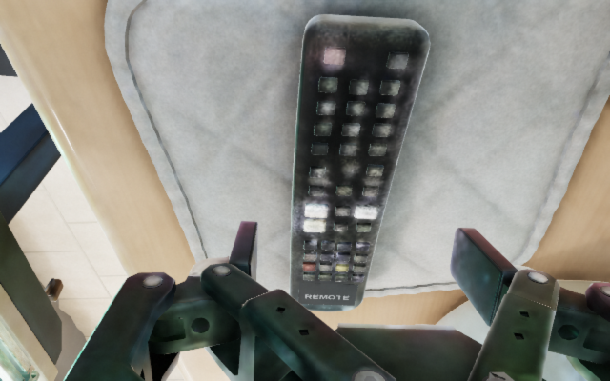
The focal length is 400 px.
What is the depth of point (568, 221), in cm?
23.9
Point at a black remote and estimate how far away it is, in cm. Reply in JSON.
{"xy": [344, 95], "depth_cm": 14.9}
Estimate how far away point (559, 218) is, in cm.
23.7
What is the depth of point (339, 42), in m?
0.14
